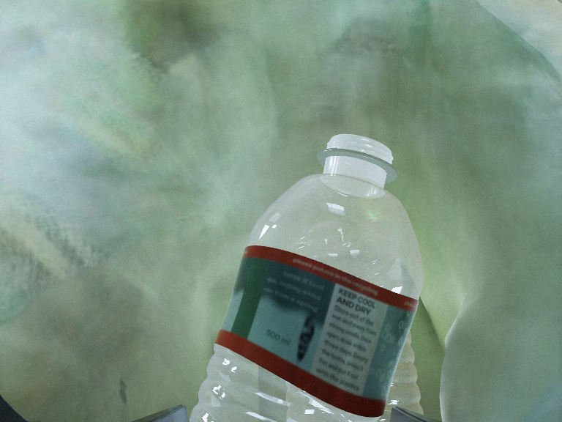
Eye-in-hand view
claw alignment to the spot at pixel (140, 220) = left: 0.058m; up: 0.061m
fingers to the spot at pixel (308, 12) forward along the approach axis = 0.050m
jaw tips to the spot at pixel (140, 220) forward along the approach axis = 0.037m
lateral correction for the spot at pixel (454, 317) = right
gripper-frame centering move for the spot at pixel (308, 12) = right: 0.006m; up: 0.134m
